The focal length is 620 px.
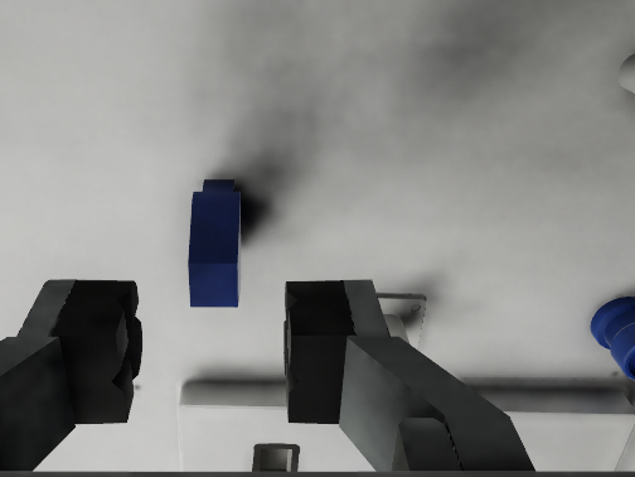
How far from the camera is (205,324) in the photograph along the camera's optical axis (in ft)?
0.503

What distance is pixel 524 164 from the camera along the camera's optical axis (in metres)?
0.139

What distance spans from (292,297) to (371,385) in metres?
0.019

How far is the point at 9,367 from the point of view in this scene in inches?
3.16

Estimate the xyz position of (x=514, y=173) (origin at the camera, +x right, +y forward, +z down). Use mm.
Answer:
(42, 140, -14)

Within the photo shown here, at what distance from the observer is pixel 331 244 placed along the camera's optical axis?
14.5cm

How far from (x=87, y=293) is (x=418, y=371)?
0.052m

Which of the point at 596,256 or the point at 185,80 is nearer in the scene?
the point at 185,80

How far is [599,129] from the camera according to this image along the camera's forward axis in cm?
13.7

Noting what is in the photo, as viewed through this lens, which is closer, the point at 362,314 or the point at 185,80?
the point at 362,314

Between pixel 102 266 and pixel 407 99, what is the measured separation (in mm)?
78

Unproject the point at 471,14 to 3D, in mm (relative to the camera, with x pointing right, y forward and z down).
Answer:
(29, 122, -43)

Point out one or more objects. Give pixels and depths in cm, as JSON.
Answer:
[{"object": "small blue block", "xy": [216, 225], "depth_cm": 11.8}, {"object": "small blue stepped cylinder", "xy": [626, 327], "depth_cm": 15.2}]

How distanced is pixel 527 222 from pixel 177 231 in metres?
0.079

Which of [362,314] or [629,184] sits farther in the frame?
[629,184]

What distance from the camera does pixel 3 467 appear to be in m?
0.083

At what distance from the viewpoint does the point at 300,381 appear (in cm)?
9.6

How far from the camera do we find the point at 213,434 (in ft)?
0.525
